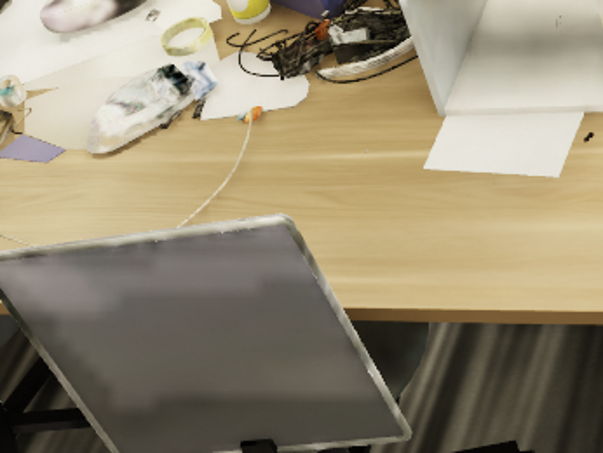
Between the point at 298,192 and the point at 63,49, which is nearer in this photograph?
the point at 298,192

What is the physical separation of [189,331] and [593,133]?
0.678m

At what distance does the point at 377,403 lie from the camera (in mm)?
2453

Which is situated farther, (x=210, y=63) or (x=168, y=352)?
(x=210, y=63)

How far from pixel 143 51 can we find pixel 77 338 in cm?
81.5

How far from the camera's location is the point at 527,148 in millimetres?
2544

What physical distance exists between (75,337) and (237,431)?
30.7 centimetres

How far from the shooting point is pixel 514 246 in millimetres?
2400

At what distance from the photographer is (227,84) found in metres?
2.917

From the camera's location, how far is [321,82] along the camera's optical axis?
2.838 metres

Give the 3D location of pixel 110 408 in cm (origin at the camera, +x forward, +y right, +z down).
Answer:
(255.1, -28.8, 27.5)

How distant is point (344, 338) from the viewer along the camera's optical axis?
2.340 meters

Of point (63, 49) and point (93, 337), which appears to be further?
point (63, 49)

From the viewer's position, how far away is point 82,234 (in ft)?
9.012

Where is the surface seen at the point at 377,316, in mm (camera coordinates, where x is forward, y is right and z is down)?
(2412, 109, 129)

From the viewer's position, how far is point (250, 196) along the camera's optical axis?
2.679 metres

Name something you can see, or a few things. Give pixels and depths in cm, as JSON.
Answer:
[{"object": "black cables", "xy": [386, 49], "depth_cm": 282.5}, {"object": "grey swivel chair", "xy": [243, 333], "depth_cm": 236.0}]

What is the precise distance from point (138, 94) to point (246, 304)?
76.7 centimetres
